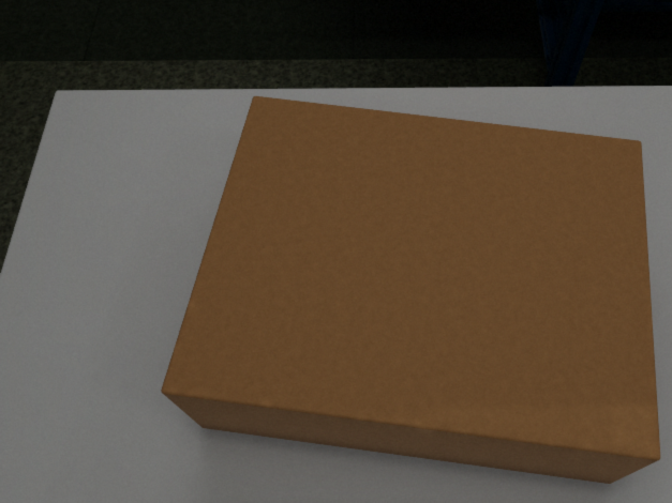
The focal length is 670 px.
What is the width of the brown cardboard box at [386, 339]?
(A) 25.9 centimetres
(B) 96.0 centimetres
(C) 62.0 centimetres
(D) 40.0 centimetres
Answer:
A
